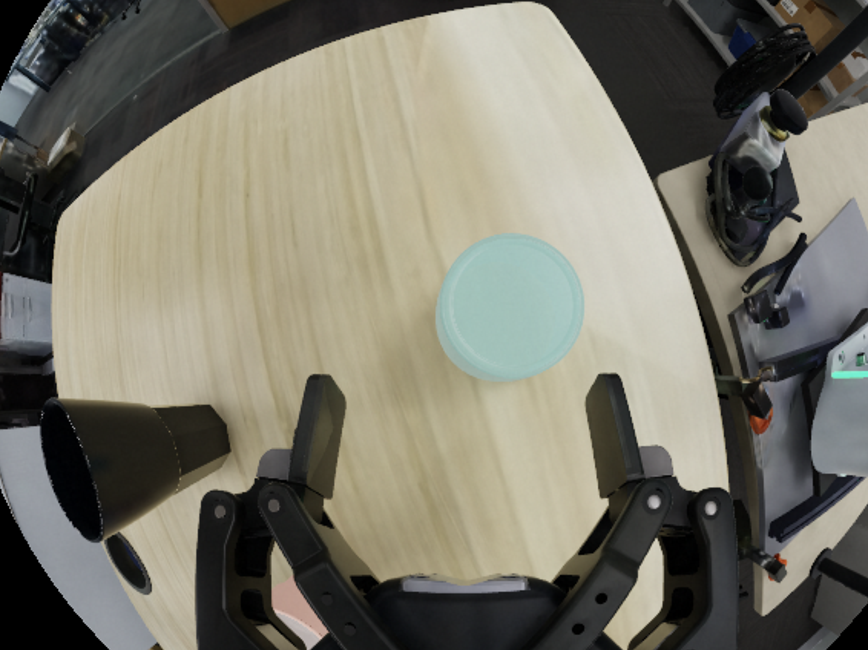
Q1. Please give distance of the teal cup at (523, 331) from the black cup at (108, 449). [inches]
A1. around 8.0 inches

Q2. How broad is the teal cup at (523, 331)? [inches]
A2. around 2.2 inches

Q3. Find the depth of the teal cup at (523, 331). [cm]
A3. around 12.8 centimetres

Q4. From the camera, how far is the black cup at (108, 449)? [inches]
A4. around 3.5 inches

